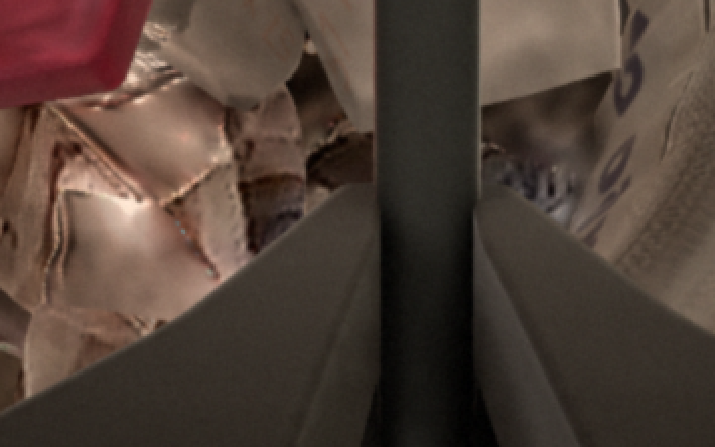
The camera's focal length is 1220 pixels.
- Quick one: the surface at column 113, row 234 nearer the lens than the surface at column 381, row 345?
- no
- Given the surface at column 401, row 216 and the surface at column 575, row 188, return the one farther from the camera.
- the surface at column 575, row 188
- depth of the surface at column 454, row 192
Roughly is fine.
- 7 cm
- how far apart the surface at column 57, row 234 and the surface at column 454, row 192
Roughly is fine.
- 15 cm
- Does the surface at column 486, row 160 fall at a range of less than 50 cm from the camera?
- yes
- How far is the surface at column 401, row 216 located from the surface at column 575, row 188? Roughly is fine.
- 17 cm
